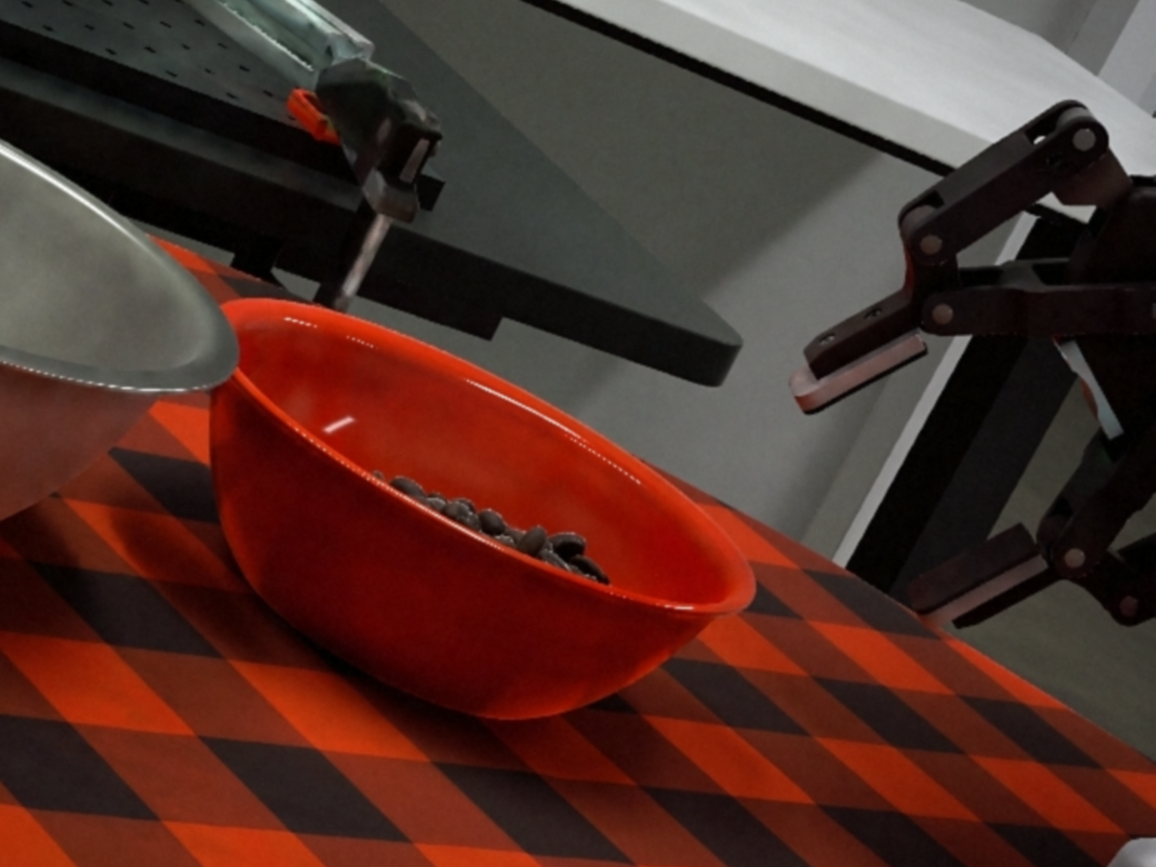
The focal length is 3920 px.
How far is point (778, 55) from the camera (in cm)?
256.2
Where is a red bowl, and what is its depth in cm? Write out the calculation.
Position in the image: (488, 449)
Endpoints: (209, 413), (679, 648)
Size in the image = √((679 - 209)² + (648 - 413)²) = 525 px
Actual size ≈ 13.5 cm
Depth = focal length · actual size / size in the image = 3920 · 13.5 / 525 = 100.8 cm
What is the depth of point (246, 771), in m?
0.906
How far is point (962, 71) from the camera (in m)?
2.923
